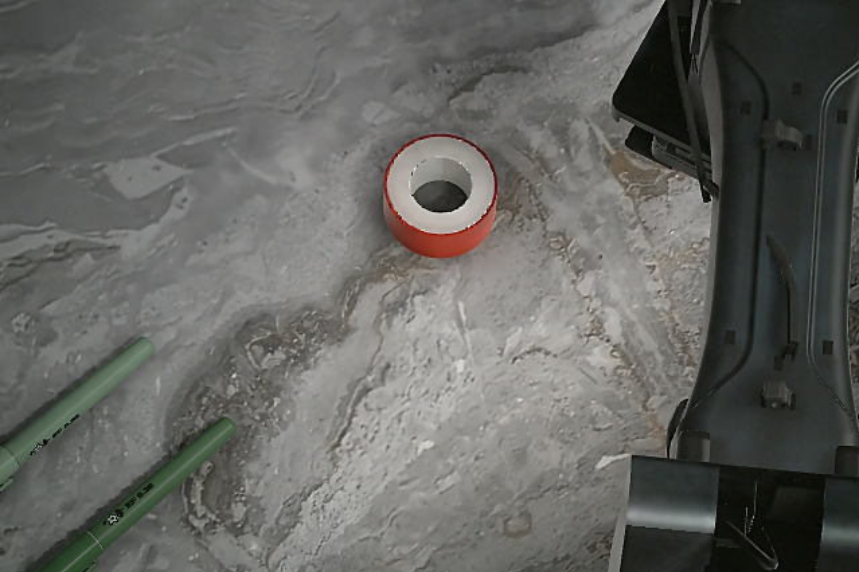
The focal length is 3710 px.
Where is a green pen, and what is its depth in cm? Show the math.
Location: (100, 388)
Opposite edges: (12, 456), (150, 341)
Span in pixels = √((150 − 12)² + (456 − 341)²) = 180 px
Physical span ≈ 7.9 cm
Depth = focal length × physical span ÷ span in pixels = 3710 × 7.9 ÷ 180 = 162.8 cm
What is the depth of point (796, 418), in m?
1.227
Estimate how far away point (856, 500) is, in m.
1.214
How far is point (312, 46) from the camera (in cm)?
168.3
